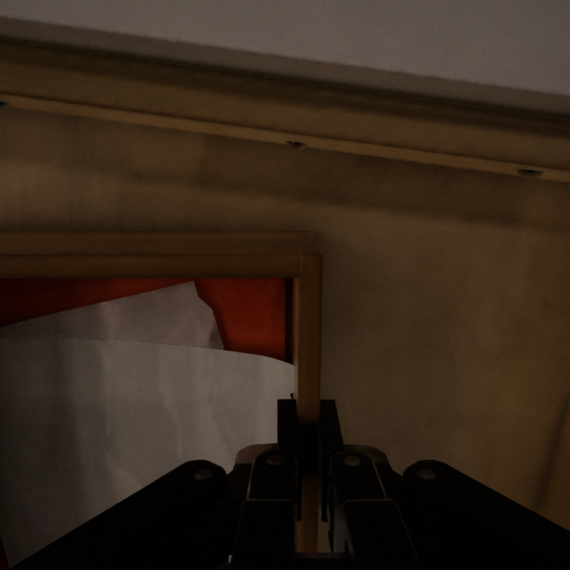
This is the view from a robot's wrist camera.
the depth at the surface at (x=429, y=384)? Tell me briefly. About 9.0 inches from the camera.
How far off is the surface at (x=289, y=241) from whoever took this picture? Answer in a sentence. Its depth is about 7.0 inches.
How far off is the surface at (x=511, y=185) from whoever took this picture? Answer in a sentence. I'd say 8.2 inches.
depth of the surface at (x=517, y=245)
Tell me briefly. Looks like 8.4 inches.
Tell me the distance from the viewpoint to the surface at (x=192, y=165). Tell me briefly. Maybe 8.1 inches.
